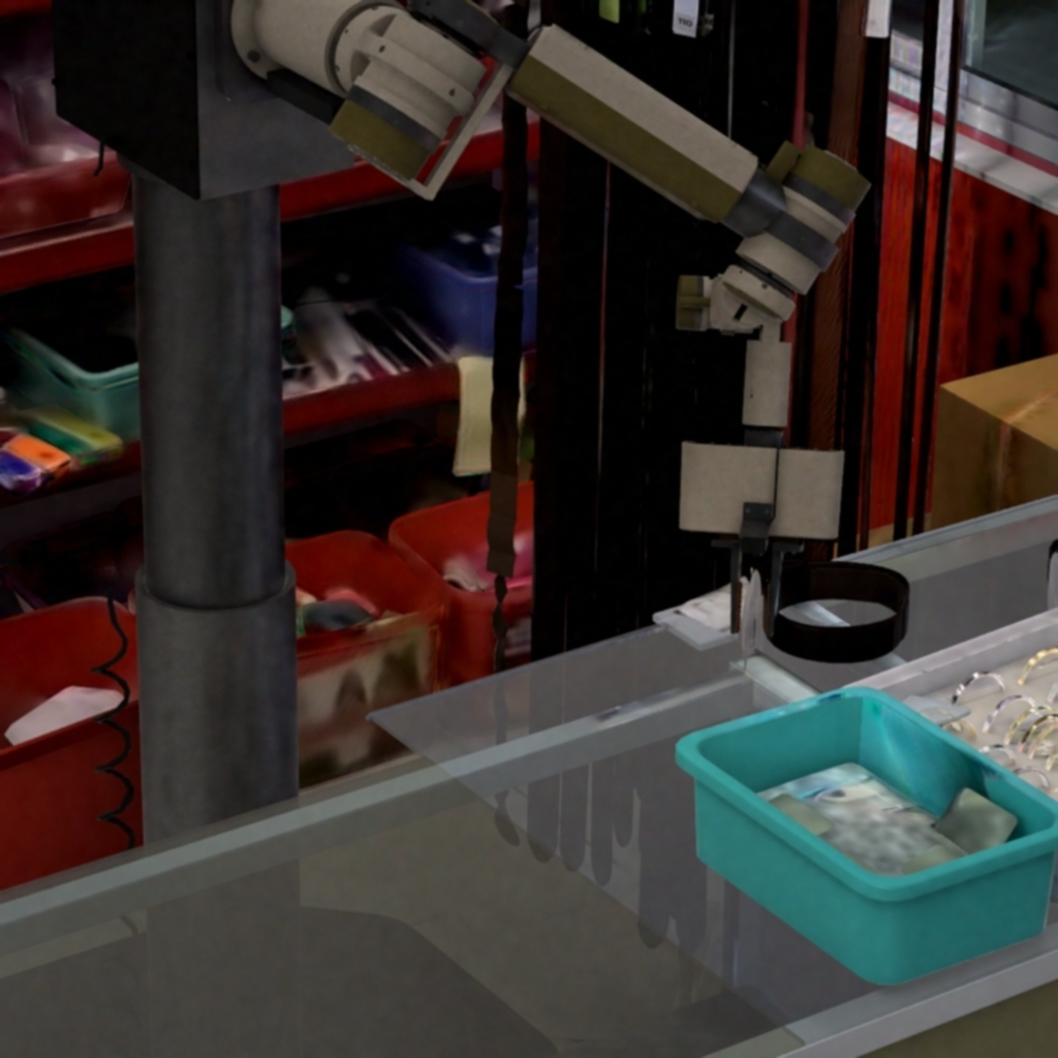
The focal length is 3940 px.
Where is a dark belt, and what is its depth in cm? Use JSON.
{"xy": [890, 590], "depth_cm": 383.3}
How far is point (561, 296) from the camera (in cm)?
421.9
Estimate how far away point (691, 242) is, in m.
4.062
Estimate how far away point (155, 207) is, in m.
3.617
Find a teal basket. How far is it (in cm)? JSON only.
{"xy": [865, 792], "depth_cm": 339.7}
